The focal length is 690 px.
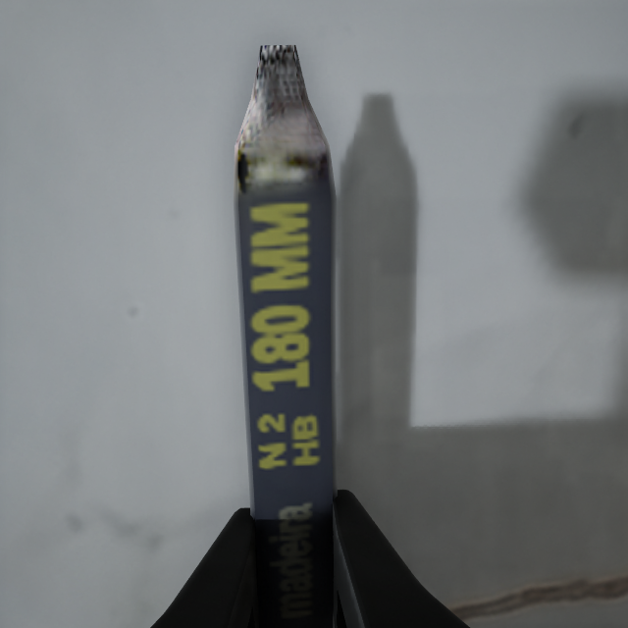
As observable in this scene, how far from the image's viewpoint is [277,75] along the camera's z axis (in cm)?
8.6

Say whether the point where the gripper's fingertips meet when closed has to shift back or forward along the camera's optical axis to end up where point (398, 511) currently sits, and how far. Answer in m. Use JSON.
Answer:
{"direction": "forward", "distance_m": 0.035}

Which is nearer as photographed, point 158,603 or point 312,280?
point 312,280

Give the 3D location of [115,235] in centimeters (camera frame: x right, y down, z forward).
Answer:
(-3.6, -1.4, 12.7)

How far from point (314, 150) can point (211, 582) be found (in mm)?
54

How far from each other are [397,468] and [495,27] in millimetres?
86

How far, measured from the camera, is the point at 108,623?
0.495 feet

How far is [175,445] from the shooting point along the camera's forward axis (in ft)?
0.459

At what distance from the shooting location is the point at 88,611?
150 millimetres

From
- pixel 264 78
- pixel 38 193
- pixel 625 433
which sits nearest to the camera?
pixel 264 78

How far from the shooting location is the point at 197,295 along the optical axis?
0.431ft

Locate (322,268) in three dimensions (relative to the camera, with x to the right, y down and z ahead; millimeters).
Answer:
(1, -6, 91)

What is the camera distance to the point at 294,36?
0.119m

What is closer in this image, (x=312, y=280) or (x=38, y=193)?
(x=312, y=280)

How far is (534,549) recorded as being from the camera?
15.2 centimetres

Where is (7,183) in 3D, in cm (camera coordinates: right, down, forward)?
(-5.5, -2.3, 12.4)

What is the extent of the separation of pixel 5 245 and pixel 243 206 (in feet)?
0.200

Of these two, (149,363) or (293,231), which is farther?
(149,363)

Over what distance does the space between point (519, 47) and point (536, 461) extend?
0.082m

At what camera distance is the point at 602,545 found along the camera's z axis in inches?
5.99

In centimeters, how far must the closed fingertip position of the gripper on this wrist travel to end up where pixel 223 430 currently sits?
3.3

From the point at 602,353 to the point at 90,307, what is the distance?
101 millimetres

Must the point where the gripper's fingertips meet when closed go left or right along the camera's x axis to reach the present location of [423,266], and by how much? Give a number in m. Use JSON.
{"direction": "right", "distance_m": 0.024}

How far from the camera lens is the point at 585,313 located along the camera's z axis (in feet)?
0.448

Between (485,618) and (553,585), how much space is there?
0.017 metres

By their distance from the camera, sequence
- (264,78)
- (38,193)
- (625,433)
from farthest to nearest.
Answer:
(625,433) > (38,193) > (264,78)

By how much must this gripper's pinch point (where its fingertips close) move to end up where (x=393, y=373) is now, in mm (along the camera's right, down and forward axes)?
(19, -23, 26)
